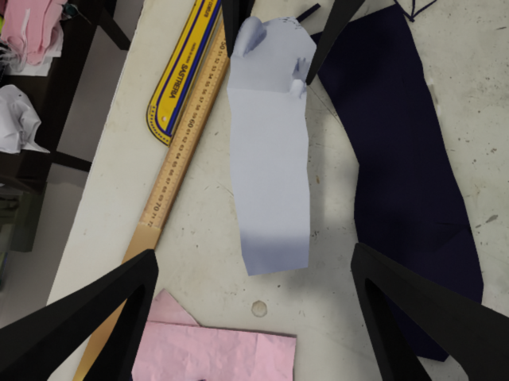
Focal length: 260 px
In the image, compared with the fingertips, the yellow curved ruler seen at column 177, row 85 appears higher.
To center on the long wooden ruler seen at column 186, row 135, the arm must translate left.
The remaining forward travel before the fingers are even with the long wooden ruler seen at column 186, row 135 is 20.4 centimetres.
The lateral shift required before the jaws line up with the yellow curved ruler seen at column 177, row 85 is 9.1 centimetres to the left.
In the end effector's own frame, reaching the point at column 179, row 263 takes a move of 8.3 centimetres to the left, 12.8 centimetres down and 12.5 centimetres forward.
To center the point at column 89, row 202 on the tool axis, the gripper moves 19.0 centimetres to the left and 7.5 centimetres down.
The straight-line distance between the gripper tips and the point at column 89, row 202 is 26.6 centimetres.
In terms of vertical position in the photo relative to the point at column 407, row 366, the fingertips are further up.
